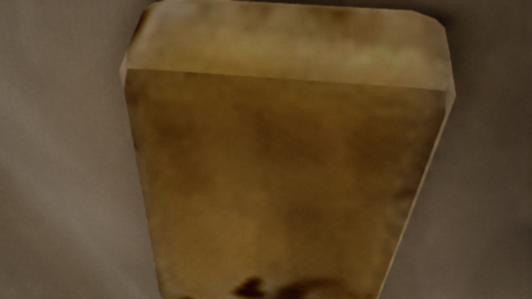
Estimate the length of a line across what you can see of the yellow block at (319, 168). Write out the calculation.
True span ~ 5.2 cm
Endpoints: (134, 158), (426, 174)
Span in pixels = sqrt((426 - 134)**2 + (174 - 158)**2) = 292 px
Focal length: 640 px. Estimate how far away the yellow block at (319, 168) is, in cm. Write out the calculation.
Depth = focal length * true span / span in pixels = 640 * 5.2 / 292 = 11.4 cm
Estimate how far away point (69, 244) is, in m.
0.196
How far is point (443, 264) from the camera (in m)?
0.175
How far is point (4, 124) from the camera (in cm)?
16.1
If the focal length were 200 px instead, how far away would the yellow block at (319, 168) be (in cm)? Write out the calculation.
Depth = focal length * true span / span in pixels = 200 * 5.2 / 292 = 3.6 cm
